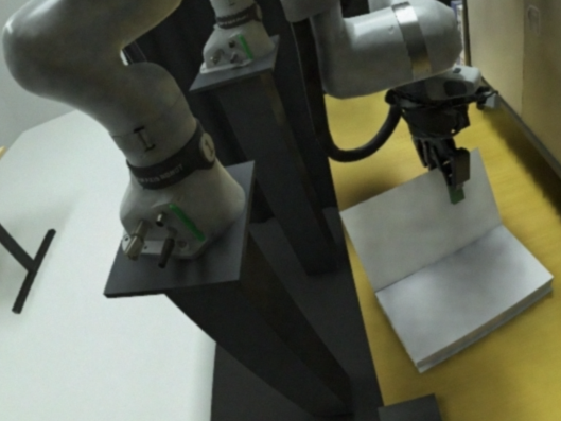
The depth at the open book at <471, 273> is fifty-eight centimetres.
Along the optical axis, the point at <209, 122> is offset behind the point at <90, 4> by one hundred twenty-two centimetres.
Looking at the point at <218, 311> and the point at <202, 234>, the one further back is the point at <218, 311>.
In this image, the depth of the point at <207, 17> is roughly one hundred twenty-four centimetres.
From the lens, the point at <205, 202> is about fifty-three centimetres away.
Seen from the camera, the point at <319, 138> lies at a depth of forty-eight centimetres.
